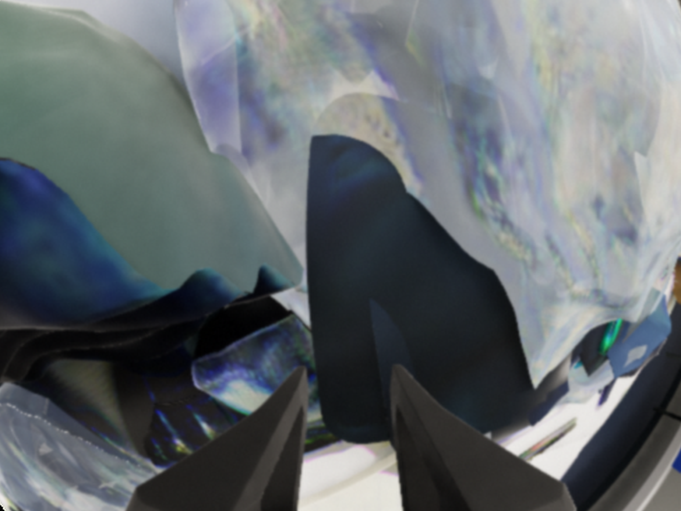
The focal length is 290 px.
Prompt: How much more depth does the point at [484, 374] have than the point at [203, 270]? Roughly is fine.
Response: 10 centimetres

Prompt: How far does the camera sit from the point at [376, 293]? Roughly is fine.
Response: 12 centimetres

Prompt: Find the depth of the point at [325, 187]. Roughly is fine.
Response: 10 centimetres

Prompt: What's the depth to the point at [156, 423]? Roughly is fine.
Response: 14 centimetres

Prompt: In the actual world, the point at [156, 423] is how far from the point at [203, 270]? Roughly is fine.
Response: 17 centimetres

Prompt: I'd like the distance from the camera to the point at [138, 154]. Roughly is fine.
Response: 4 centimetres

